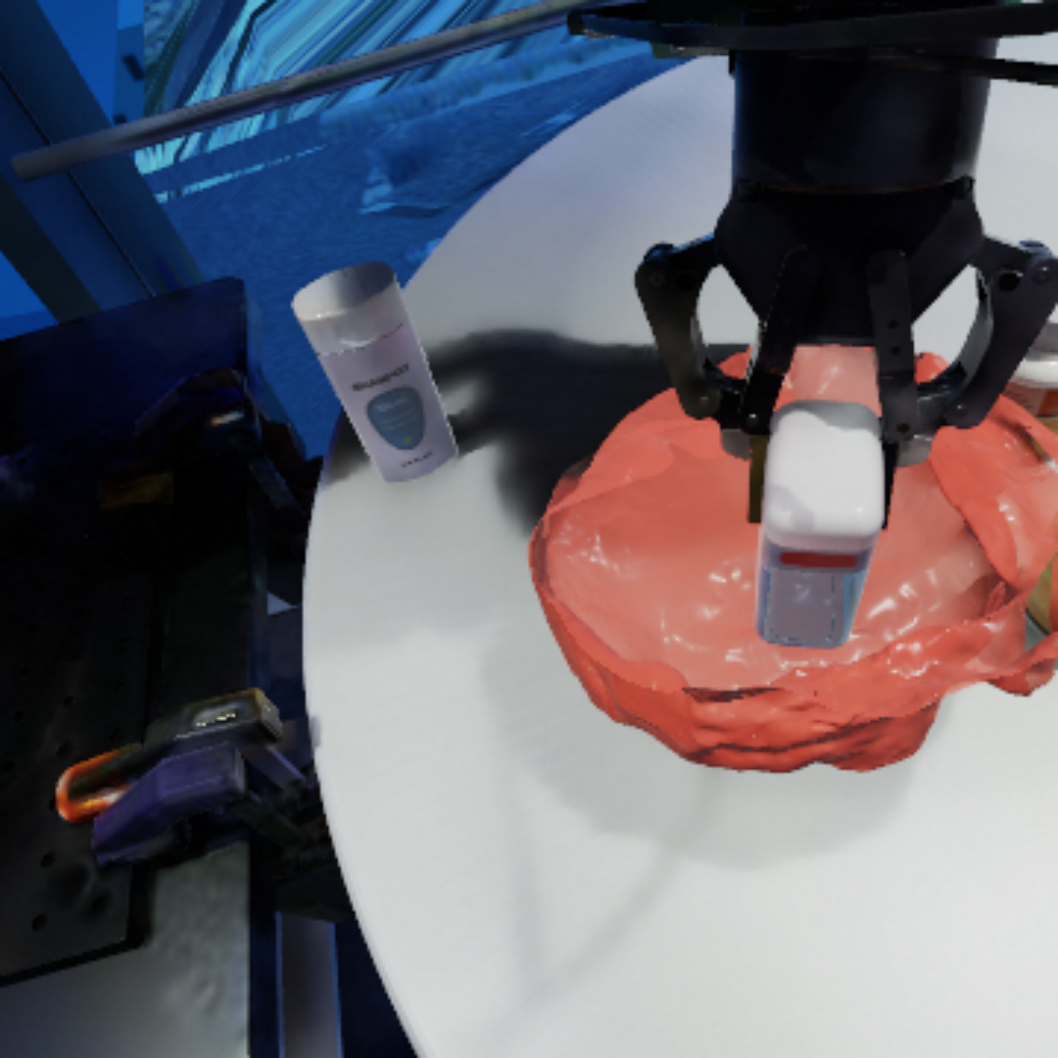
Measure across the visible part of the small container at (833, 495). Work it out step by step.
Actual size ~ 4.0 cm
Edges: (761, 519), (881, 530)
Size in the image = sqrt((881 - 761)**2 + (530 - 519)**2) = 121 px
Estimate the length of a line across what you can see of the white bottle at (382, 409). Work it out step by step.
Actual size ~ 4.5 cm
Edges: (351, 423), (435, 387)
Size in the image = sqrt((435 - 351)**2 + (423 - 387)**2) = 91 px
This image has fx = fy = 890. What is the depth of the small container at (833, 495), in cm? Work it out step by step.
Depth = focal length * actual size / size in the image = 890 * 4.0 / 121 = 29.4 cm
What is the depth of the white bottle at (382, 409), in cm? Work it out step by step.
Depth = focal length * actual size / size in the image = 890 * 4.5 / 91 = 44.0 cm
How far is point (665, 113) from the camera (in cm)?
64.7
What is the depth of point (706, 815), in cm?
35.4
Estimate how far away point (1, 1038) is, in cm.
35.0
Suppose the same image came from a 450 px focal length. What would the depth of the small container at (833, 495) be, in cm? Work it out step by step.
Depth = focal length * actual size / size in the image = 450 * 4.0 / 121 = 14.9 cm
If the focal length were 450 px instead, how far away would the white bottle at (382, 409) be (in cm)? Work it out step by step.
Depth = focal length * actual size / size in the image = 450 * 4.5 / 91 = 22.3 cm
